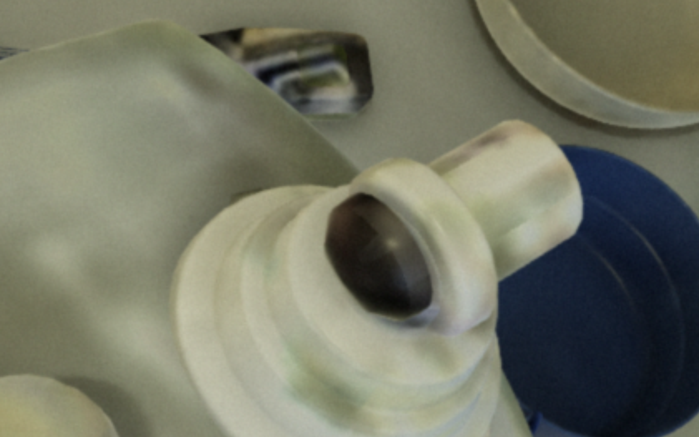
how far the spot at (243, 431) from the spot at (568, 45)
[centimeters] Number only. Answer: 35.2
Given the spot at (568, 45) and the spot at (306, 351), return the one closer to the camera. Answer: spot at (306, 351)
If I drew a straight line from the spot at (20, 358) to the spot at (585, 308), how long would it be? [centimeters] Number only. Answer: 31.3
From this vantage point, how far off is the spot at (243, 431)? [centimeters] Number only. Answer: 21.0
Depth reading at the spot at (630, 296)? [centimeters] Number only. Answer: 49.1
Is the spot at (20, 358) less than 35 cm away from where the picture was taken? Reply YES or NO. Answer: YES.
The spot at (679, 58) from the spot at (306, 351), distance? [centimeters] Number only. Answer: 37.7
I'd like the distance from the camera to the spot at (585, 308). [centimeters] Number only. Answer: 48.4
